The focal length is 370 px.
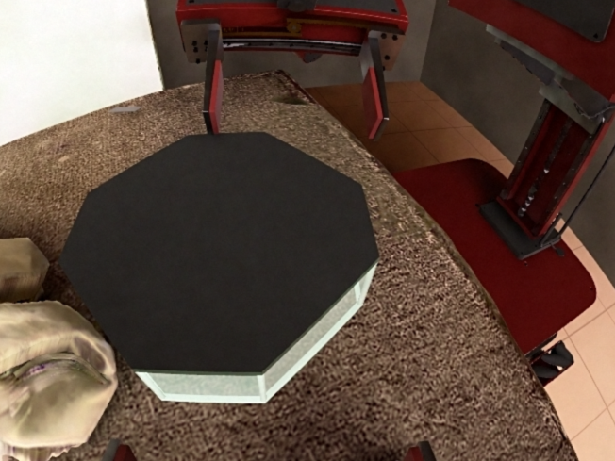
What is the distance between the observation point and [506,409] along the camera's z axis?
0.149 meters

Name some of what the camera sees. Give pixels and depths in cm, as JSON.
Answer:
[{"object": "octagonal container", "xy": [248, 277], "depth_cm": 14.5}]

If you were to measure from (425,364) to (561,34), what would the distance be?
43.3 centimetres

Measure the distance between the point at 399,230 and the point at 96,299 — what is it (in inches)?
6.82

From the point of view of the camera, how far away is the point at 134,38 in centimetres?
87.6

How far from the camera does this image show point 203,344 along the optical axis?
123 mm

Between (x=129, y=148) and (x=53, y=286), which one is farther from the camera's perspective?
(x=129, y=148)

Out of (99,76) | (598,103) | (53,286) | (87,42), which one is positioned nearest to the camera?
(53,286)

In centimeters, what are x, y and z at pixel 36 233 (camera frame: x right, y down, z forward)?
(-18.6, -0.2, 20.6)

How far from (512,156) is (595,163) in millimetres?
484

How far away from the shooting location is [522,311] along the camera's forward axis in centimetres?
66.0

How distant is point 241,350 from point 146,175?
0.115m

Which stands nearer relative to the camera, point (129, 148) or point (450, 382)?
point (450, 382)

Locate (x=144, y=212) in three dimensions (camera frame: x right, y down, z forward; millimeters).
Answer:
(-79, -10, 167)

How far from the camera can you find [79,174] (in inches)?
9.78

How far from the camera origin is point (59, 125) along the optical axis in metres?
0.302

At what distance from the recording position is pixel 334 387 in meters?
0.155

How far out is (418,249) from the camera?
21.5 cm
